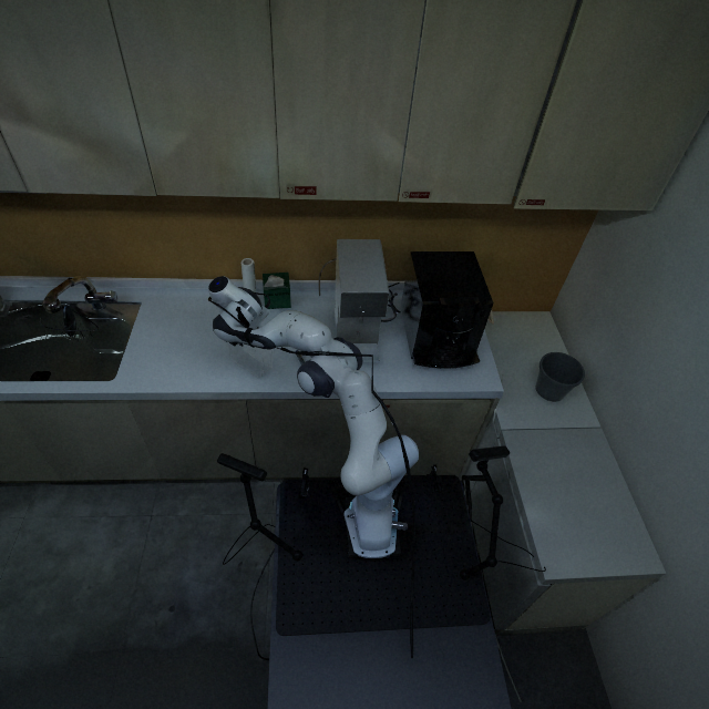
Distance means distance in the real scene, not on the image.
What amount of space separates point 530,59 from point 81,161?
1366 mm

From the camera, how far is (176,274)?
7.664 feet

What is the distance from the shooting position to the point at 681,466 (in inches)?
67.36

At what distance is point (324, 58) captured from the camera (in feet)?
4.63

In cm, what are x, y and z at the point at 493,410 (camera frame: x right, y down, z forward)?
(59.4, 23.9, 219.2)

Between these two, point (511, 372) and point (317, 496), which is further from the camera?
point (511, 372)

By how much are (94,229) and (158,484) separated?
129.1 centimetres

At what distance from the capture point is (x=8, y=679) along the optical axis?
2.04 metres

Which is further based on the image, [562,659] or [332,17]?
[562,659]

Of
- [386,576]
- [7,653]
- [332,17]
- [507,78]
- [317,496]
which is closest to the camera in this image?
[332,17]

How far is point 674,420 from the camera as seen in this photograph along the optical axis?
5.734 feet

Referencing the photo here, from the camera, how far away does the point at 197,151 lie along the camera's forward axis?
5.202 ft

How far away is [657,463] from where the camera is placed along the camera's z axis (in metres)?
1.83

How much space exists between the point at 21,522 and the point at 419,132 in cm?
249.7

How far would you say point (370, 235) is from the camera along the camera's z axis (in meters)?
2.24

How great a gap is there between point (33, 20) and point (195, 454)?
167.7 cm

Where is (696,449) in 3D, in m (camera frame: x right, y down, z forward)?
(1.098, 0.304, 1.647)
